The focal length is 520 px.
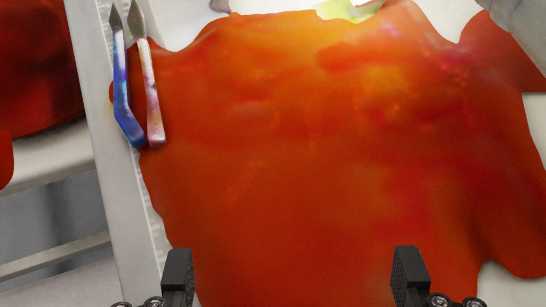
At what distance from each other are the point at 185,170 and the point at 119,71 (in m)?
0.087

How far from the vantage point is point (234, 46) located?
1.109ft

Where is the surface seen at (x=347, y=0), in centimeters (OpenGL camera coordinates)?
(5.4, 11.0, -37.2)

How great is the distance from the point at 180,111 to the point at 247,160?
56mm

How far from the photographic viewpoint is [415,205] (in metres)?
0.251

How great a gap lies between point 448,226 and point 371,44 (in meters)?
0.142

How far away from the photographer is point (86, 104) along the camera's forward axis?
338mm

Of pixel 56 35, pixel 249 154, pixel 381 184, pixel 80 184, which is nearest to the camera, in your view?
pixel 381 184

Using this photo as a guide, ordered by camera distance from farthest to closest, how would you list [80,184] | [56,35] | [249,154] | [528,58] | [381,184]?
[80,184], [56,35], [528,58], [249,154], [381,184]

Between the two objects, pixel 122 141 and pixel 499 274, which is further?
pixel 122 141

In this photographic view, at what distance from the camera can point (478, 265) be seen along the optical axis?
0.262m

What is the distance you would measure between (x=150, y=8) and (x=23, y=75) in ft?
1.229

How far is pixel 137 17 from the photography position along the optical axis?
356 mm

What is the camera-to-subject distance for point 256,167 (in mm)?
282

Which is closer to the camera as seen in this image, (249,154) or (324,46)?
(249,154)

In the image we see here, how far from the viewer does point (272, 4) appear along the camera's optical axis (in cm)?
37.5

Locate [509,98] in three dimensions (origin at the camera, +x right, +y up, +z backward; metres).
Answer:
(0.141, 0.033, -0.308)

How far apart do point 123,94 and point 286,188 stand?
0.123 m

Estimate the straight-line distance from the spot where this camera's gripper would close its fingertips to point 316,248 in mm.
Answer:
65

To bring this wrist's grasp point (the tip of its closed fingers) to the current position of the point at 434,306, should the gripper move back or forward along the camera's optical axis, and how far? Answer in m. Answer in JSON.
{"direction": "back", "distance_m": 0.027}

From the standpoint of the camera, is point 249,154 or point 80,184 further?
point 80,184

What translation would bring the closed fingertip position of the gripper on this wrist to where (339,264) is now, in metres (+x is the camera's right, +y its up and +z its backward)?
(0.024, -0.010, -0.057)

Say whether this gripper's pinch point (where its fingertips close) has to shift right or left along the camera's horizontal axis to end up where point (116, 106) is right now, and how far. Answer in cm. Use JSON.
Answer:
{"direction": "left", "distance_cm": 10.2}

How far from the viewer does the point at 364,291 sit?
9.14 inches

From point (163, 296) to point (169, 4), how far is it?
0.893 feet

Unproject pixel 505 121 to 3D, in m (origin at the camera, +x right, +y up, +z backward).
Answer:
(0.132, 0.018, -0.293)

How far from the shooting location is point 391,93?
308mm
